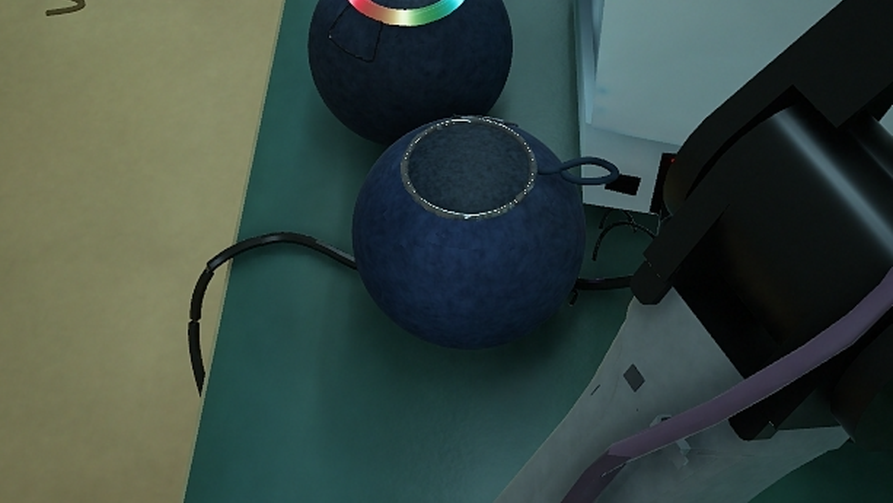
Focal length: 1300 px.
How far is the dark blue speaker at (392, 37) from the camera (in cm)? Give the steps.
Physical size ≈ 12.6 cm
Endpoints: (307, 44), (510, 29)
Size in the image = √((510 − 307)² + (44 − 29)²) = 204 px
Depth = focal length × physical size / size in the image = 1300 × 12.6 / 204 = 80.3 cm
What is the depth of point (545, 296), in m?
0.69
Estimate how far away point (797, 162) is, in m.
0.35
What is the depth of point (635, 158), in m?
0.74
